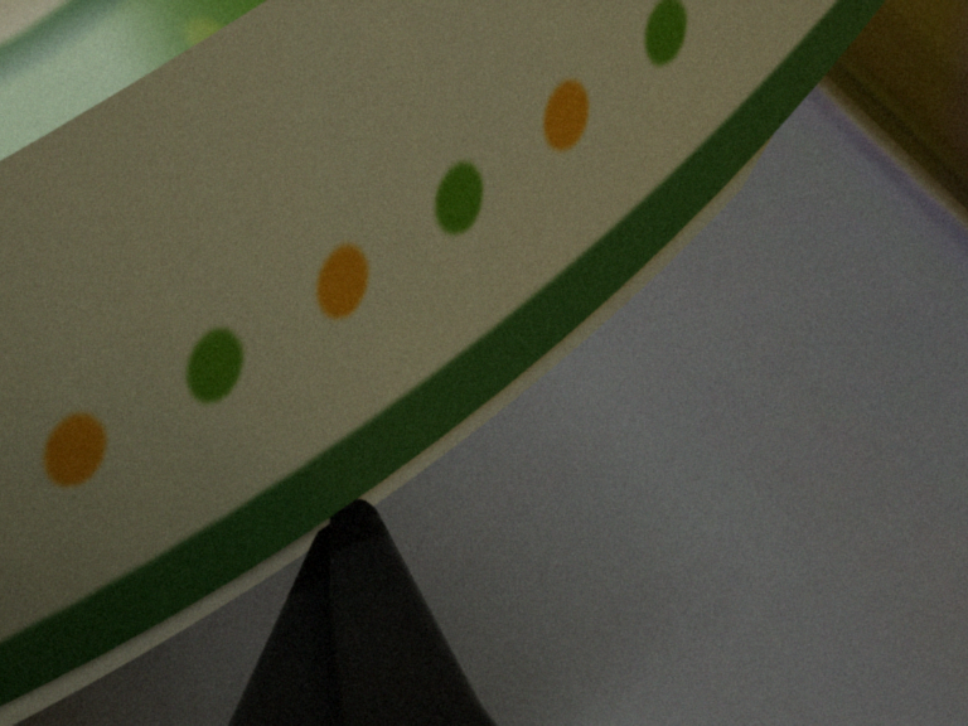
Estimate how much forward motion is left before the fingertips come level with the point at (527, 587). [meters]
It's 0.106 m.

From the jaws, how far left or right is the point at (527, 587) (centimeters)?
Probably 3.6 cm to the right.

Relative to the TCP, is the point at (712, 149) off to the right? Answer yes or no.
Yes.

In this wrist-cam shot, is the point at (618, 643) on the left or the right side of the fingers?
Right for the point at (618, 643).

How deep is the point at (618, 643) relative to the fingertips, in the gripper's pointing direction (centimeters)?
About 9.7 cm, forward only.

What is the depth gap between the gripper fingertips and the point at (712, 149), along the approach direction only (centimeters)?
0.9 cm from the fingertips.

